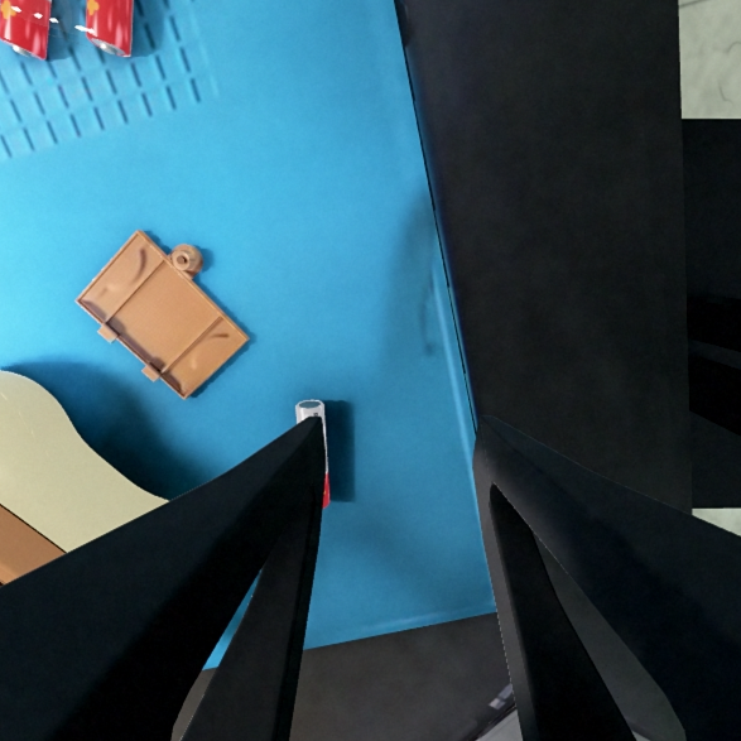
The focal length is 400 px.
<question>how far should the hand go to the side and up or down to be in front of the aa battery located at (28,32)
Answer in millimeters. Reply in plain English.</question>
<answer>102 mm left and 82 mm up, then it's aligned.</answer>
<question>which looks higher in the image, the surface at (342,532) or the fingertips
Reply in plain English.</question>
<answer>The fingertips are higher in the image.</answer>
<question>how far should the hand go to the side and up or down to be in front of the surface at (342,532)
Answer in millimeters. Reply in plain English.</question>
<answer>22 mm left and 87 mm down, then it's aligned.</answer>
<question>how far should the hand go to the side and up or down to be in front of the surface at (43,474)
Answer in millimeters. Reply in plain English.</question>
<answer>116 mm left and 38 mm down, then it's aligned.</answer>
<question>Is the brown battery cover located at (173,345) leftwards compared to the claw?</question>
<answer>yes</answer>
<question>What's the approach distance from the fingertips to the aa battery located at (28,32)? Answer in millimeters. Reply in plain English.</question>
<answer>The aa battery located at (28,32): 77 mm.</answer>
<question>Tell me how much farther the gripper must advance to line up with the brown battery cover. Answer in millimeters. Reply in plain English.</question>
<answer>63 mm from the fingertips.</answer>
